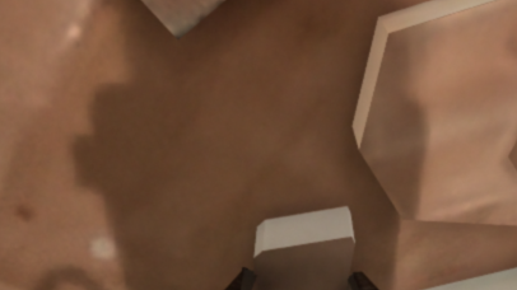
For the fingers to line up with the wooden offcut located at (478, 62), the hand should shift 4.0 centimetres to the right.
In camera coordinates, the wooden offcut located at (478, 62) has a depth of 11.1 centimetres.
